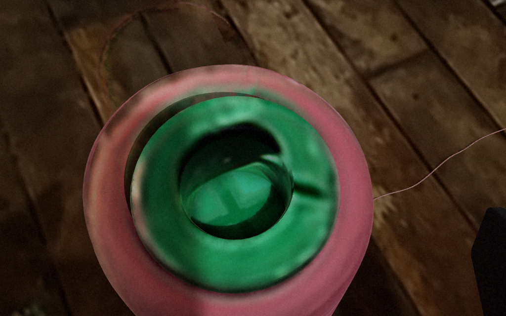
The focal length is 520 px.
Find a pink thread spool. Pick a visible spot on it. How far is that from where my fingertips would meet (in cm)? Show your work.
Where the fingertips would meet: at (233, 228), depth ~ 10.7 cm
Pink thread spool: at (233, 151), depth ~ 8.5 cm
Ahead = object depth - fingertip depth = 8.5 - 10.7 = -2.2 cm
Right of the fingertips ~ 0.1 cm
Down from the fingertips ~ -1.5 cm
Total distance = sqrt(ahead**2 + right**2 + down**2) = sqrt((-2.2)**2 + 0.1**2 + (-1.5)**2) = 2.7 cm
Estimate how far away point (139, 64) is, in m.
0.23
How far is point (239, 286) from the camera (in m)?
0.07
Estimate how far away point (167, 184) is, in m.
0.07
